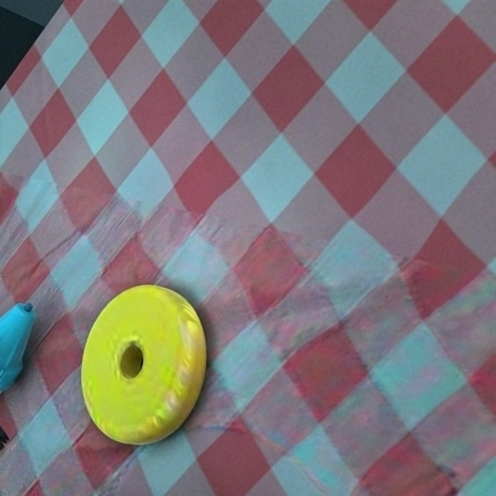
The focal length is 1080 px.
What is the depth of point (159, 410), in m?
0.50
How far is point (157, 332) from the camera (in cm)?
51.6
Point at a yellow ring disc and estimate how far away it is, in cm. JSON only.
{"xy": [172, 340], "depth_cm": 50.9}
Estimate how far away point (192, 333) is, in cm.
50.5
